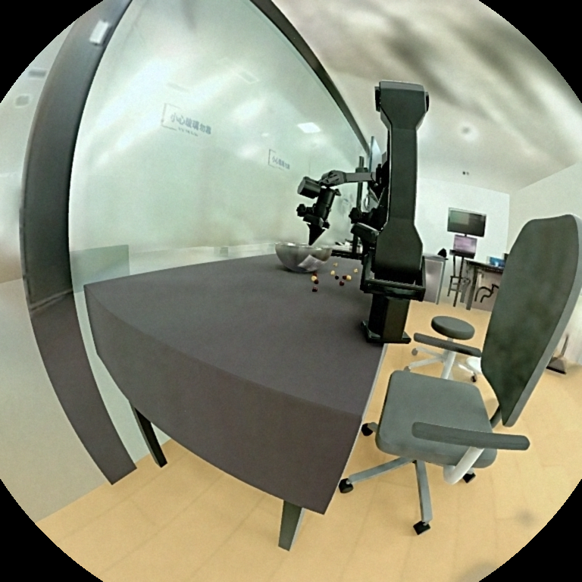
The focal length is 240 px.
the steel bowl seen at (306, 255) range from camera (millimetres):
747
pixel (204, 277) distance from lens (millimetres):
646
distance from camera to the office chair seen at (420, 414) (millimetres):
621
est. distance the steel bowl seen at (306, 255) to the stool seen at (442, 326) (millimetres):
1189
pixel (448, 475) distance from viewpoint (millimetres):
404
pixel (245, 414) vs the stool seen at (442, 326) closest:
pixel (245, 414)
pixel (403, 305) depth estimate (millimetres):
291
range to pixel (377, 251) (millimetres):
309
